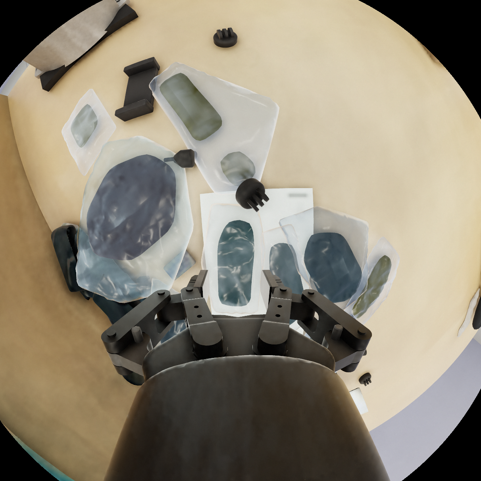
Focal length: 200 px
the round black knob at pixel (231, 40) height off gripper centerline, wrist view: up 25.7 cm
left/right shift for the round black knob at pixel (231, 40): left 0.3 cm
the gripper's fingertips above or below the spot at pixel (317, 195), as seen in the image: below
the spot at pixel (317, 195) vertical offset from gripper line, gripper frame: up 7.7 cm
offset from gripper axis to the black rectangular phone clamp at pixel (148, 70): left 9.2 cm, up 22.2 cm
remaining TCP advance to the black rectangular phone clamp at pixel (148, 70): 2.6 cm
